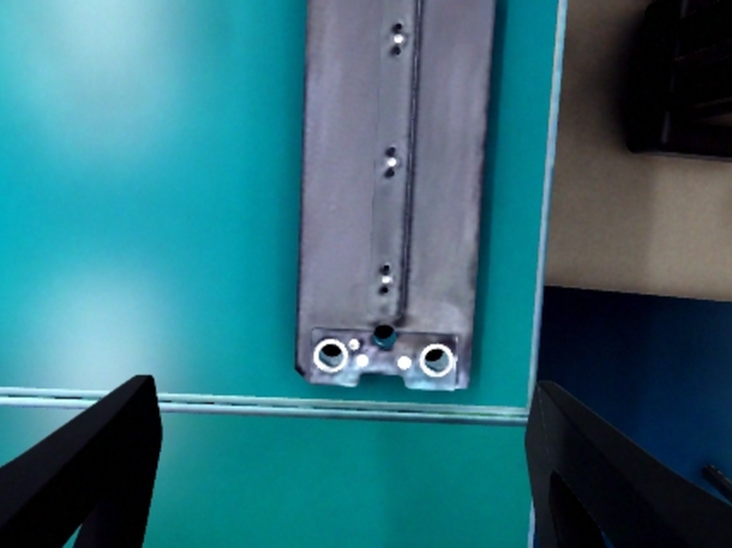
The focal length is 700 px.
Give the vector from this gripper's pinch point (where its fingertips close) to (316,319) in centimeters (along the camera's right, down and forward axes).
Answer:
(-1.1, -0.9, 8.9)

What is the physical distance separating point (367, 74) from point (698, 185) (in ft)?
2.234

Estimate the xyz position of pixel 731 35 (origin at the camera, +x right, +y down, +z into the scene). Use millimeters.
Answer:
(306, -200, 588)

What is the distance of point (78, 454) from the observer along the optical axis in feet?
0.275

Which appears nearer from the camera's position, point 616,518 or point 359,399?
point 616,518

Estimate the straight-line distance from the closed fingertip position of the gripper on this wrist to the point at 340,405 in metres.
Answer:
0.106

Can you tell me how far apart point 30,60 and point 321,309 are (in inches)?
4.52

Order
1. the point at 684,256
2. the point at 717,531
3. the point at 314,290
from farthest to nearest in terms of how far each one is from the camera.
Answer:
the point at 684,256, the point at 314,290, the point at 717,531

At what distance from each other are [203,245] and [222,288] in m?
0.015

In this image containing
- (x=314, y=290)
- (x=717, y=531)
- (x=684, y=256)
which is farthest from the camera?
(x=684, y=256)

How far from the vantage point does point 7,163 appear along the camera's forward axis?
0.211 meters

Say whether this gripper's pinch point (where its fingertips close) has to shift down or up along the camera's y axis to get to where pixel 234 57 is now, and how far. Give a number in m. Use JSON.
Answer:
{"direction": "up", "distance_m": 0.087}

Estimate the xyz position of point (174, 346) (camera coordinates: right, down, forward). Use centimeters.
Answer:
(-6.1, 2.3, 22.0)

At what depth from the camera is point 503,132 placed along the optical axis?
8.32 inches

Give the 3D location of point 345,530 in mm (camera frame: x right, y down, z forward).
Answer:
(-7, 84, 229)

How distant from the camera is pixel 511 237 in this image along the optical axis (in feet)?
0.708

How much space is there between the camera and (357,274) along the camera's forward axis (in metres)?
0.206

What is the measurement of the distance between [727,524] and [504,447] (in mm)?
157

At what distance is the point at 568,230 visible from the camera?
2.549ft

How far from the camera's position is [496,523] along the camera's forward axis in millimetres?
229

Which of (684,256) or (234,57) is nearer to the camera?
(234,57)

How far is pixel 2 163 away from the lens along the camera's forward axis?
0.693 ft

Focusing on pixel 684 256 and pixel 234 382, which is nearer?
pixel 234 382

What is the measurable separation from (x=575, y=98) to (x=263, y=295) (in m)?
0.629

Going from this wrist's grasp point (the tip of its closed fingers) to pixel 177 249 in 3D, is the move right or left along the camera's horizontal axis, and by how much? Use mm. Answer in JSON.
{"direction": "left", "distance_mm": 55}

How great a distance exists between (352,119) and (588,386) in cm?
88.7

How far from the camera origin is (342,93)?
19.8 centimetres
